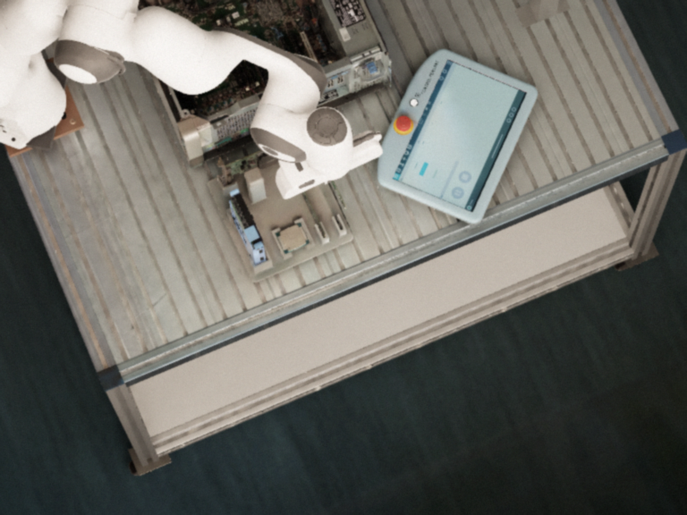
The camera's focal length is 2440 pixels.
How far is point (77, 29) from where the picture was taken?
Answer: Looks like 13.3 feet.
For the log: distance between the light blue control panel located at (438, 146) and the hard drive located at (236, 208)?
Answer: It's about 1.4 feet.
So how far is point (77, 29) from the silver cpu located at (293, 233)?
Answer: They're about 2.4 feet apart.
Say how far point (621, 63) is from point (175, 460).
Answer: Around 4.5 feet, point to point.
